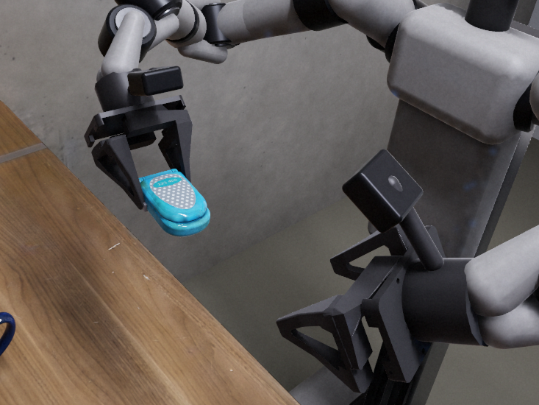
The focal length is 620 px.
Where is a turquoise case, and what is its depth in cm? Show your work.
Pixel: (165, 188)
Edge pixels: (155, 220), (191, 184)
Size in the image = sqrt((191 - 155)^2 + (220 - 184)^2) = 51 px
True size: about 5.5 cm
Distance from the camera = focal length * true size / size in the image = 620 * 5.5 / 51 = 66.9 cm
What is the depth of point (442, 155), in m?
0.90
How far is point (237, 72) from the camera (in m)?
1.80
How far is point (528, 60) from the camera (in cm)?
75.9
